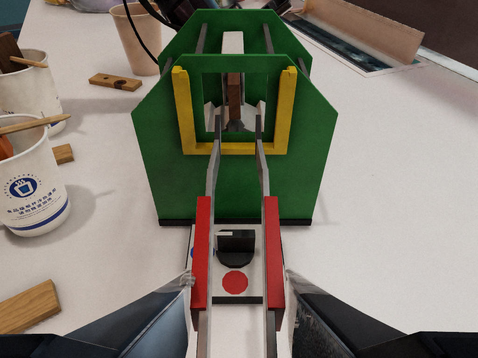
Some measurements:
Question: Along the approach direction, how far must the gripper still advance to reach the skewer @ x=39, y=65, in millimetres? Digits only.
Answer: 231

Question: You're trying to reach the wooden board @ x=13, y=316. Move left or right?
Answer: left

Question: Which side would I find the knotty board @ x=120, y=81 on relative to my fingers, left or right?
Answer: left

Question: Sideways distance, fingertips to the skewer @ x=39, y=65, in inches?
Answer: left by 8.1

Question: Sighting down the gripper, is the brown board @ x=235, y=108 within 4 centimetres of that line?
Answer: no

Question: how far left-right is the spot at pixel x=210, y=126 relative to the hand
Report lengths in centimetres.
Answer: left by 2.4

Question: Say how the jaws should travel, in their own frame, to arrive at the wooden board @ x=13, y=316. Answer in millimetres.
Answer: left by 154, down by 70, forward by 91

